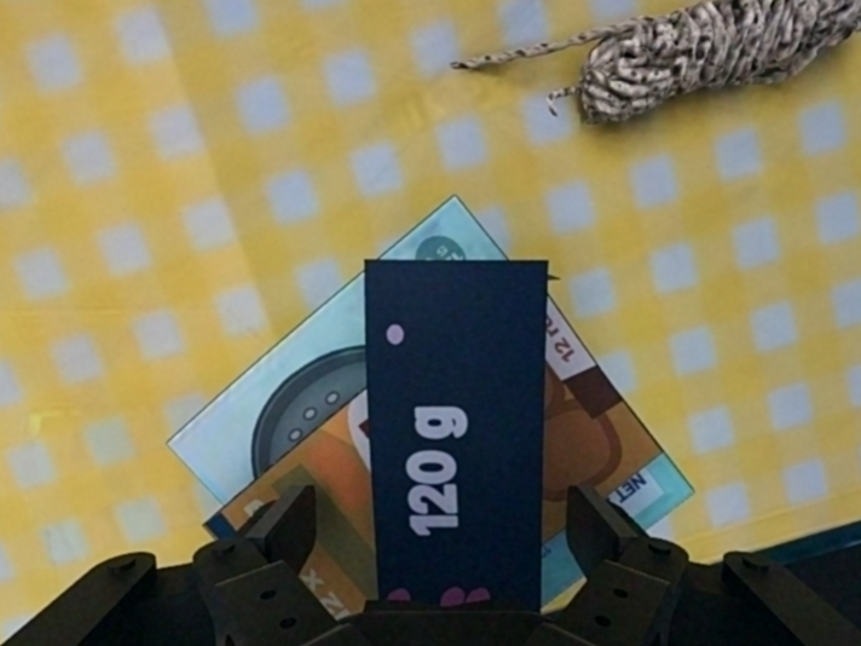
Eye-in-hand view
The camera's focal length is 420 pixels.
Prompt: Work out where to send the fingers, relative to themselves, to reach the speckled rope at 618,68. [centimetres] Tell me briefly.
Response: Roughly 9.2 centimetres right, 19.3 centimetres up and 8.8 centimetres forward.

Prompt: Could you work out how far sideways the hand needs to shift to line up with point 658,251? [centimetres] Tell me briefly.
Response: Close to 13.8 centimetres right.

Prompt: Would point 475,28 remain out ahead of the end effector after it moves 6.4 centimetres forward?
Response: Yes

Prompt: Shift the hand to face point 475,28: how much over and up or down? [centimetres] Tell me briefly.
Response: About 2.1 centimetres right and 23.6 centimetres up.

Prompt: By how much should the gripper move forward to bring its tips level with point 658,251? [centimetres] Tell me briefly.
Response: Something like 12.8 centimetres.

